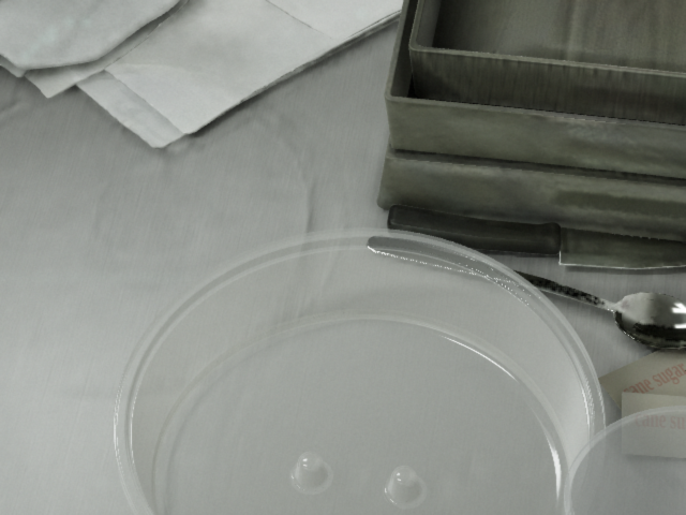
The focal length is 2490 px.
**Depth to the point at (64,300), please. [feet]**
4.7 feet

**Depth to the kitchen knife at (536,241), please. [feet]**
4.7 feet

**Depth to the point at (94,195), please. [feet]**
4.9 feet

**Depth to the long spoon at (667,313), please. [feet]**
4.6 feet

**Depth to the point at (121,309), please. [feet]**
4.7 feet

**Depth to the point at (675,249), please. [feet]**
4.7 feet

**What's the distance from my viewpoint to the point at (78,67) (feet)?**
5.1 feet

